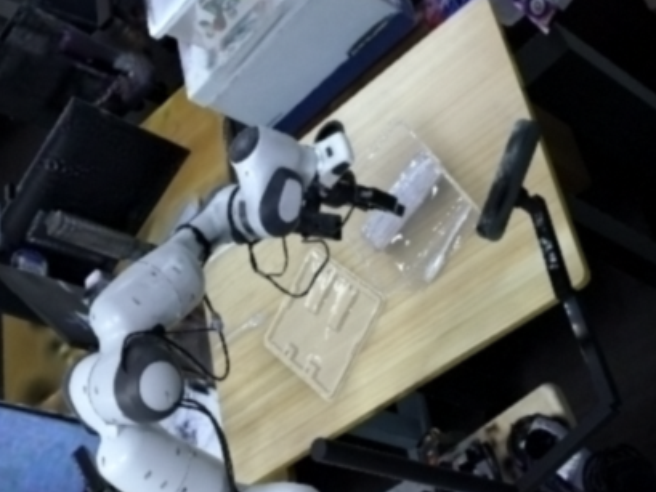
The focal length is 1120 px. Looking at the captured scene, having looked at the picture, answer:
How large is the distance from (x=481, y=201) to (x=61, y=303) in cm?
96.8

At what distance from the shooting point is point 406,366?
6.685 ft

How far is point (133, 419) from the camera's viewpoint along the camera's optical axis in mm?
1551

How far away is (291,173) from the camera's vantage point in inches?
71.26

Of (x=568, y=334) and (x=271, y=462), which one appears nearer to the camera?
(x=271, y=462)

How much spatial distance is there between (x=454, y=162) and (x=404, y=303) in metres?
0.281

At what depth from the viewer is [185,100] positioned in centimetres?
319.2

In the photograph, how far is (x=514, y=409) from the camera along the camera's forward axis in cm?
195.3

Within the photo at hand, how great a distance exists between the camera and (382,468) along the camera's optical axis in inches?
52.34

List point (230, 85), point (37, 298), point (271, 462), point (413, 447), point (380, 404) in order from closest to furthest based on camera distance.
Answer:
point (380, 404) → point (271, 462) → point (37, 298) → point (230, 85) → point (413, 447)

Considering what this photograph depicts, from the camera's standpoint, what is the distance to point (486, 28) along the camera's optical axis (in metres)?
2.146

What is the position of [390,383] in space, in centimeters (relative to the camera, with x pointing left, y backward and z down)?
(-11.5, -205.3, 25.3)

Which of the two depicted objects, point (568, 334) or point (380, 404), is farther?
point (568, 334)

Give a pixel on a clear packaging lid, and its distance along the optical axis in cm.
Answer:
[344, 303], 219.2 cm

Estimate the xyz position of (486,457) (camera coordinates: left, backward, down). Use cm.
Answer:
(-27.9, -196.1, 37.1)

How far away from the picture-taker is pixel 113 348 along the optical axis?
1.599 m

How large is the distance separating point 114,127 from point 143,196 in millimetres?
206

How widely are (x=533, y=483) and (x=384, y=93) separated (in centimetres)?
103.9
